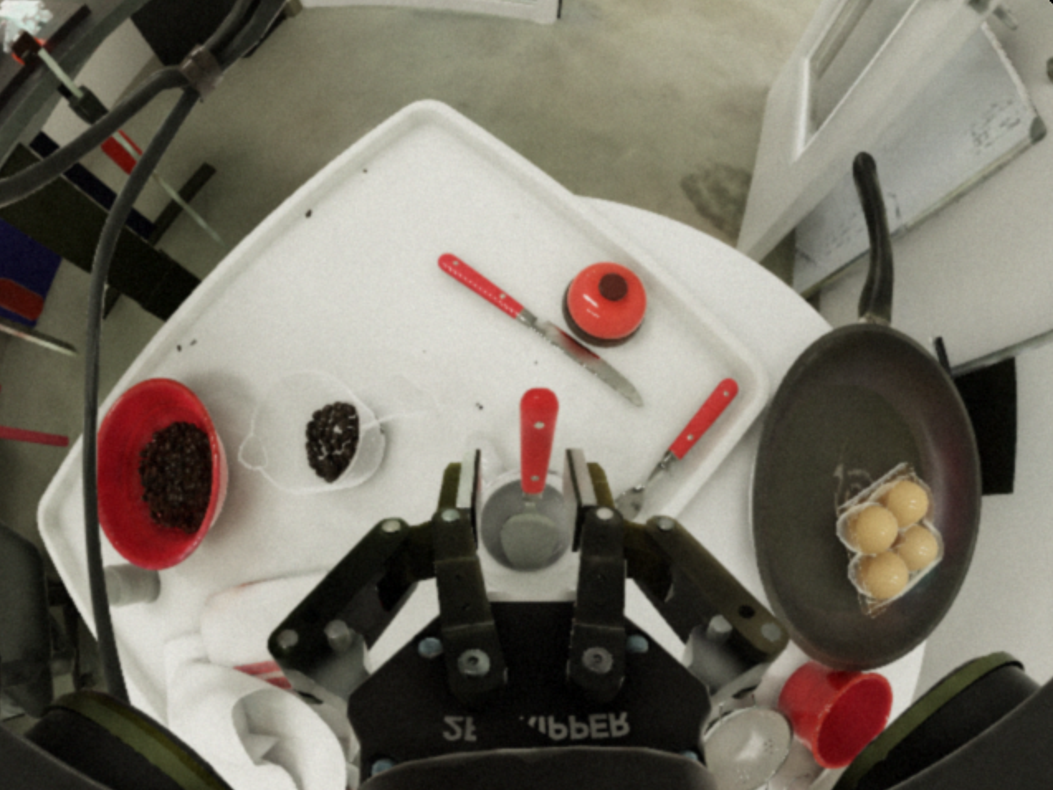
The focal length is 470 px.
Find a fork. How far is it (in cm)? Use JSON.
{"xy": [721, 397], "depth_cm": 36.3}
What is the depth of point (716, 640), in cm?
10.3
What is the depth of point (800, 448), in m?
0.366
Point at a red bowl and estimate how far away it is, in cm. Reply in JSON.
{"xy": [133, 407], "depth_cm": 33.3}
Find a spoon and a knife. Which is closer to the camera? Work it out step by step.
Spoon: at (538, 423), depth ≈ 21.4 cm
Knife: at (480, 285), depth ≈ 37.8 cm
Compare the depths: 21.4 < 37.8
Closer: spoon
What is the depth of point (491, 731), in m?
0.082
